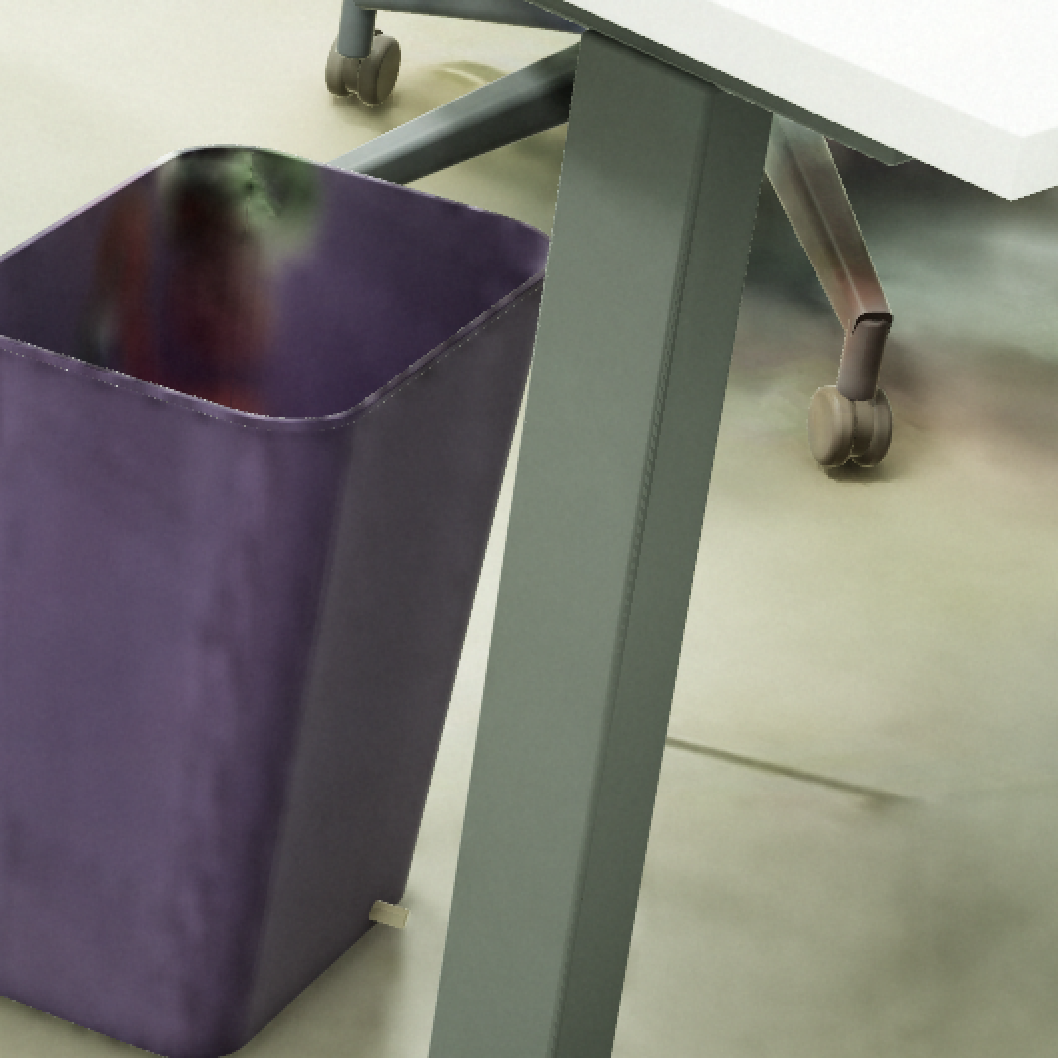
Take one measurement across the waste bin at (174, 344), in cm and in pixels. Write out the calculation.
Actual size ≈ 51.0 cm
Edges: (73, 1023), (281, 152)
Size in the image = sqrt((281 - 73)^2 + (1023 - 152)^2) = 895 px
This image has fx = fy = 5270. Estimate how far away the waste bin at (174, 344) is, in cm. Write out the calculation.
Depth = focal length * actual size / size in the image = 5270 * 51.0 / 895 = 300.3 cm
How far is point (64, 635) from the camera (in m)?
2.800
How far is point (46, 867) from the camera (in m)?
2.884
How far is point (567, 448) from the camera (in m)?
2.456
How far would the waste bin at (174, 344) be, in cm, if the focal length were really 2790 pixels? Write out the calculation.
Depth = focal length * actual size / size in the image = 2790 * 51.0 / 895 = 159.0 cm
